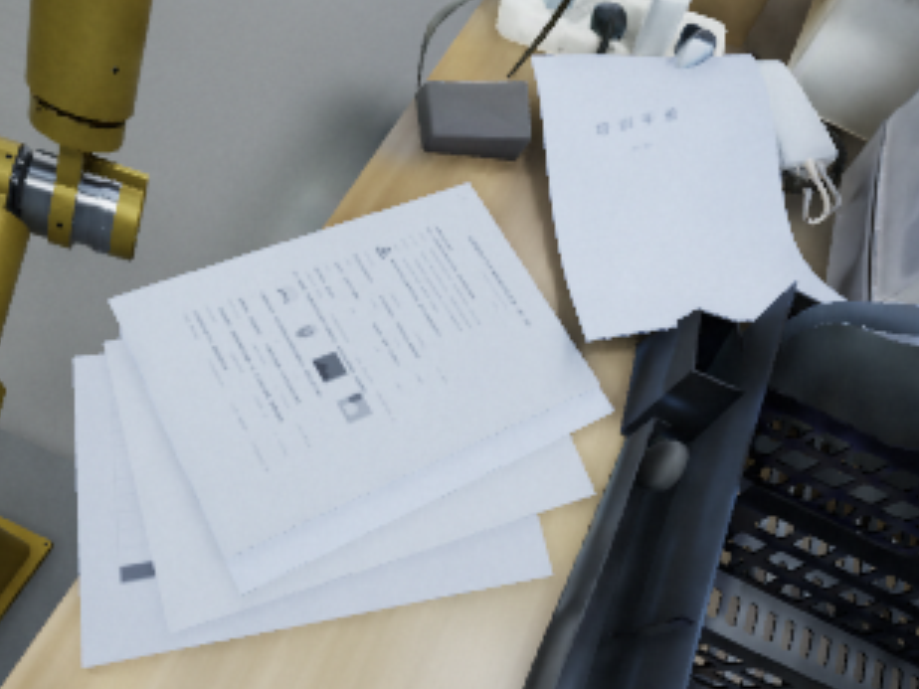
The range from the camera to the white paper sheets at [284, 350] is 19.8 inches.
Judging from the image, the white paper sheets at [284, 350] is about 11.6 inches long.
